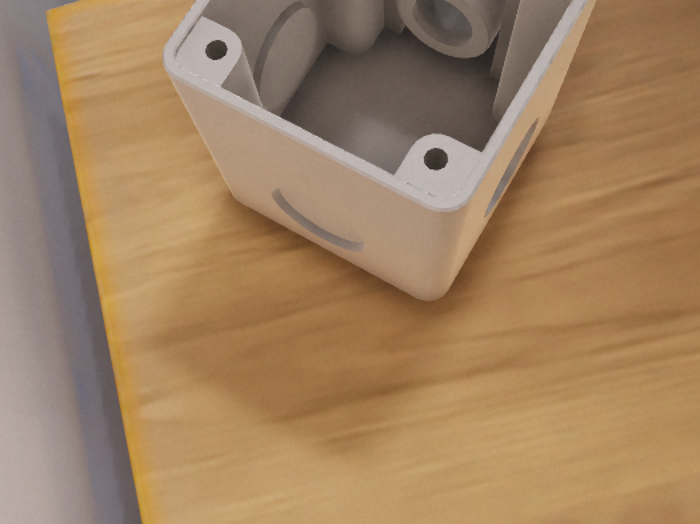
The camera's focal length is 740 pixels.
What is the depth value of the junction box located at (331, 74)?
7.0 inches.
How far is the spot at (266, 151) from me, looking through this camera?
5.0 inches.
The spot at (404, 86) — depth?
6.9 inches.
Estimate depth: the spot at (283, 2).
5.9 inches.
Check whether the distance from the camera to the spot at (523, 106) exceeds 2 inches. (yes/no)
Yes.
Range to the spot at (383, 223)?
5.1 inches.
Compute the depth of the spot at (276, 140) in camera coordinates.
4.7 inches.
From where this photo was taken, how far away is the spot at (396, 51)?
7.0 inches.
